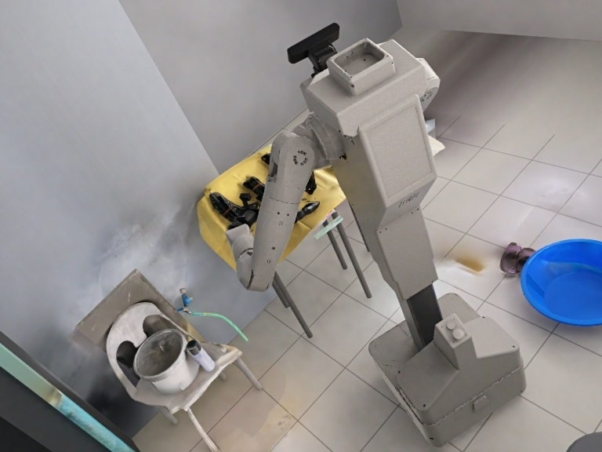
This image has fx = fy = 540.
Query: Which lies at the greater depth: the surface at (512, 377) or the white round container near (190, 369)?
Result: the white round container near (190, 369)
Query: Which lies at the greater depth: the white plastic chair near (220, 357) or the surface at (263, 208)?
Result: the white plastic chair near (220, 357)
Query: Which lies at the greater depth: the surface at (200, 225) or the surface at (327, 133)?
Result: the surface at (200, 225)
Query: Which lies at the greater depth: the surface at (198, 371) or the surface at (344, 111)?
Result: the surface at (198, 371)
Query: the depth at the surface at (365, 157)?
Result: about 1.40 meters
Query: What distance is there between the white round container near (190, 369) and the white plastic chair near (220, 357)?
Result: about 0.16 meters
